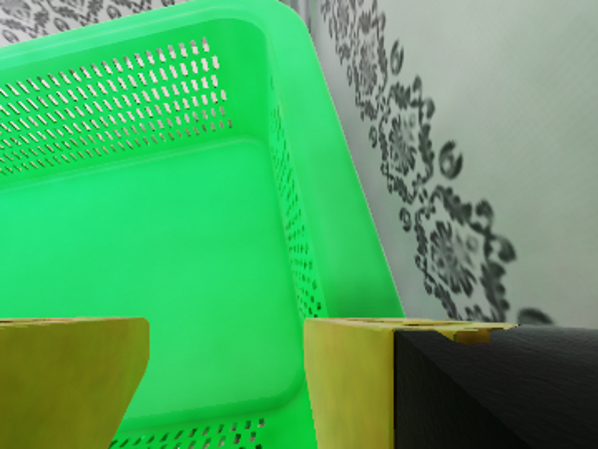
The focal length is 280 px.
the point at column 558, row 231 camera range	0.074m
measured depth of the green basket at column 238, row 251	0.198m
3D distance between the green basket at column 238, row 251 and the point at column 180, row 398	0.094m
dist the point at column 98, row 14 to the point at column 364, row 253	0.369m
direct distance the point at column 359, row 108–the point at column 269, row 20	0.085m
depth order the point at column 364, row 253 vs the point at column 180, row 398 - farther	the point at column 180, row 398
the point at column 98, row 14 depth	0.259m
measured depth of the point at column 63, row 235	0.207m
